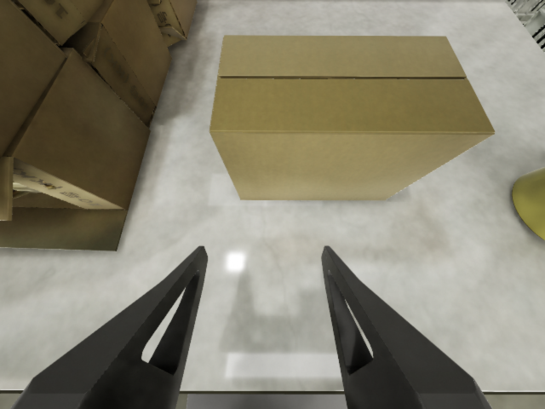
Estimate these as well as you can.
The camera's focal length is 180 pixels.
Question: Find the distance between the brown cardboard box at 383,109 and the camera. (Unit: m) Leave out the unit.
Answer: 0.116

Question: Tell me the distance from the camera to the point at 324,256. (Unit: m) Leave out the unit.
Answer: 0.117

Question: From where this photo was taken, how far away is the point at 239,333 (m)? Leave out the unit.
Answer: 0.173

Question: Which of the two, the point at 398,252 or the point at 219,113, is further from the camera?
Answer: point at 398,252

